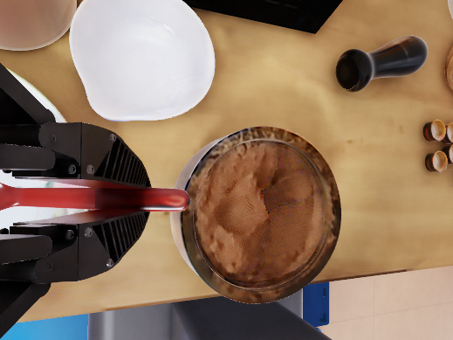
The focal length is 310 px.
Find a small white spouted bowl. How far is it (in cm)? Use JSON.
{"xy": [129, 42], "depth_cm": 28.6}
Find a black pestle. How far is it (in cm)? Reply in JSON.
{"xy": [353, 79], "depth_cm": 35.2}
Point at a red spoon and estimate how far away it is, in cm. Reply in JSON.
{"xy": [172, 199], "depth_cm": 17.4}
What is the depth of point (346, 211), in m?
0.387
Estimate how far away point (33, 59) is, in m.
0.262
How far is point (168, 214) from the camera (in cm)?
30.3
